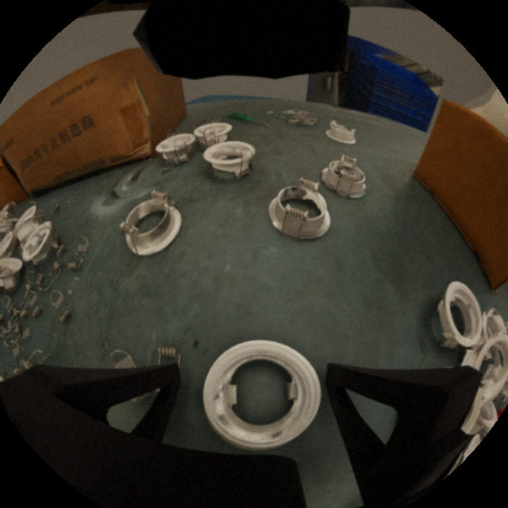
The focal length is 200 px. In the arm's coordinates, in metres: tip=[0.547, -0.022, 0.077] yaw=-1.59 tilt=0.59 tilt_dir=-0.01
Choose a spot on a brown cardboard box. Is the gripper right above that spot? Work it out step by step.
Brown cardboard box: pixel (103, 98)
Going straight down, the gripper lands at: (253, 377)
Gap right in the picture ≈ -0.207 m
Gap up in the picture ≈ 0.269 m
Picture right, in the arm's axes = (cos(yaw), sin(yaw)) = (cos(-1.59), sin(-1.59)) = (-0.019, -1.000)
Picture up, in the arm's axes = (-sin(yaw), cos(yaw)) = (1.000, -0.019)
Move = gap right × picture right + gap up × picture up = -0.207 × (-0.019, -1.000) + 0.269 × (1.000, -0.019) = (0.273, 0.202) m
Goal = tip + move = (0.547, -0.022) + (0.273, 0.202) = (0.820, 0.180) m
Distance to move = √(0.273² + 0.202²) = 0.340 m
Lined up (within 0.02 m)? 0.340 ≥ 0.02, so no
